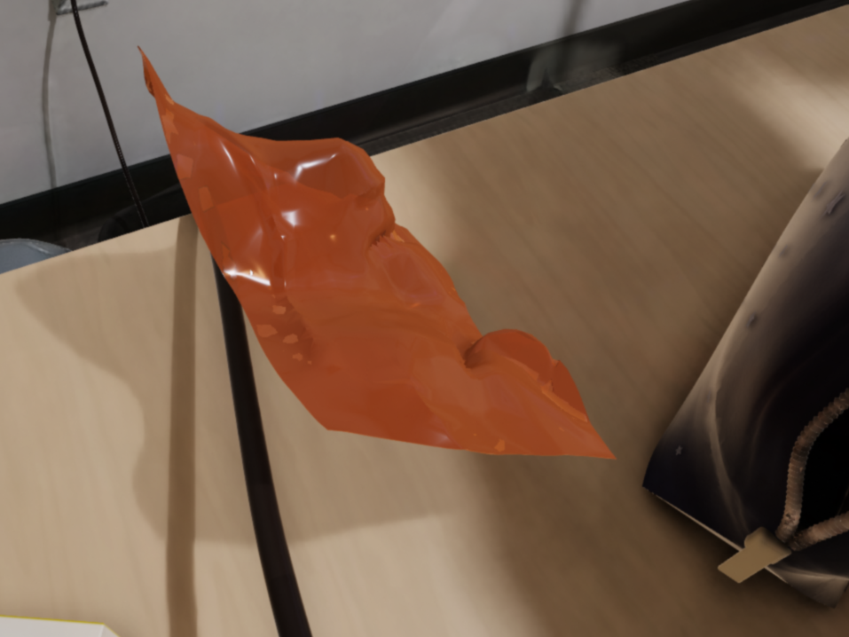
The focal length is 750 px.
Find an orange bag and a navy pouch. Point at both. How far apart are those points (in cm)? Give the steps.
Orange bag: pixel (354, 349), depth ≈ 15.9 cm
Navy pouch: pixel (759, 390), depth ≈ 16.3 cm
Offset in the image plane ≈ 8.9 cm
Depth offset = 16.3 - 15.9 = 0.4 cm
Straight-line distance = √(offset in the image plane² + depth offset²) = √(8.9² + 0.4²) = 8.9 cm
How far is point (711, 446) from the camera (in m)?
0.19
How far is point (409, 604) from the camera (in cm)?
19.6
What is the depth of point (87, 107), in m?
1.10
